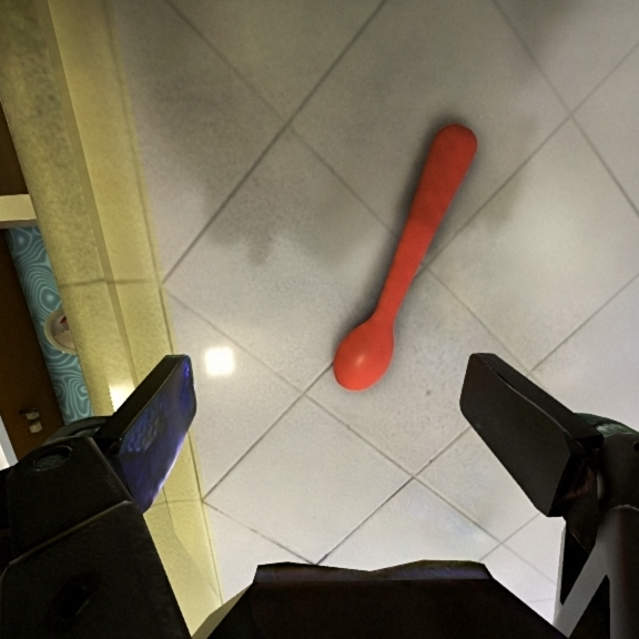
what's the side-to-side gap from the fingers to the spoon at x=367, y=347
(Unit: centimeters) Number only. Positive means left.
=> -2.9
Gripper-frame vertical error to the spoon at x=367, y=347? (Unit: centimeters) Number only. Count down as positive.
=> +2.5
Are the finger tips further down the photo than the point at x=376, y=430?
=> no
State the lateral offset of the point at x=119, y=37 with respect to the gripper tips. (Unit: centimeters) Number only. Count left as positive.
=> +9.2
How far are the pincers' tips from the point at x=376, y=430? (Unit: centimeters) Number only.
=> 12.2
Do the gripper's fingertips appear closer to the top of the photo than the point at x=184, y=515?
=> yes
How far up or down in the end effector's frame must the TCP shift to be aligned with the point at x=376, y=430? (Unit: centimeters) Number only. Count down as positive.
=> +9.2
